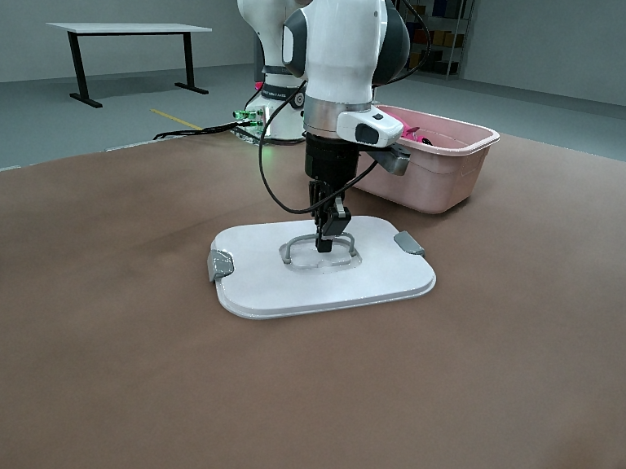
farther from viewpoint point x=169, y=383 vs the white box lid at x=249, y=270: The white box lid at x=249, y=270
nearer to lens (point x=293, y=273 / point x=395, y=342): Point x=395, y=342
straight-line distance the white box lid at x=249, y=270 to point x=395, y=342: 233 millimeters
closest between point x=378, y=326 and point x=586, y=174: Point x=378, y=326
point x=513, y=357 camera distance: 518 millimeters
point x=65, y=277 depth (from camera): 607 millimeters
